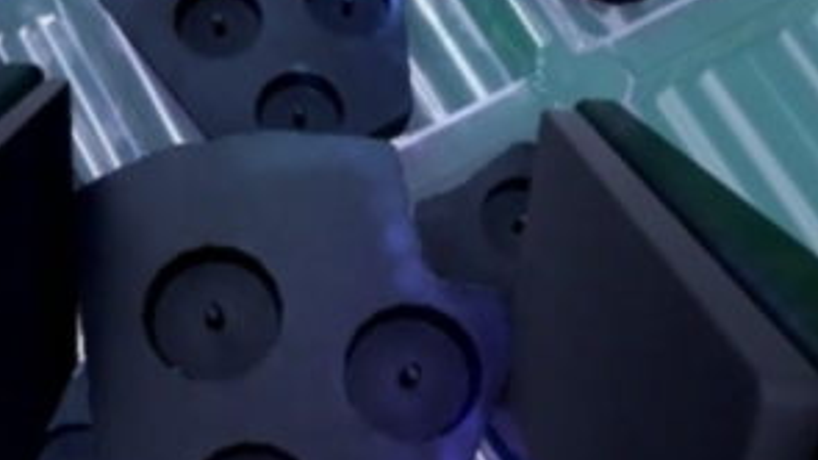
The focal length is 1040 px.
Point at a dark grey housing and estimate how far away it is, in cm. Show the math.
Location: (286, 345)
Edges: (89, 405), (512, 357)
Span in pixels = sqrt((512 - 89)**2 + (405 - 357)**2) = 426 px
True span ~ 4.0 cm
Depth = focal length * true span / span in pixels = 1040 * 4.0 / 426 = 9.8 cm
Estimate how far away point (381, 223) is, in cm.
10.3
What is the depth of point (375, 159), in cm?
10.5
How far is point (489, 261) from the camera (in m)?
0.147
